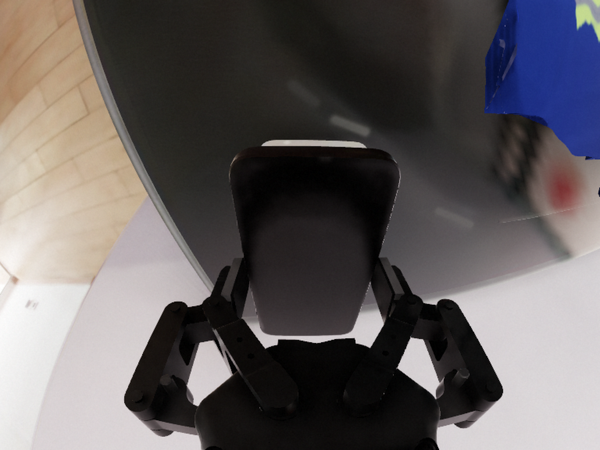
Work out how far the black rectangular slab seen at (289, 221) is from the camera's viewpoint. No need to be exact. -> 13 cm.
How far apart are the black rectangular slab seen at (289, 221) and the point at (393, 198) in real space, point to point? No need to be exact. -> 5 cm.
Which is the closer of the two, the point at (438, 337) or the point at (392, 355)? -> The point at (392, 355).
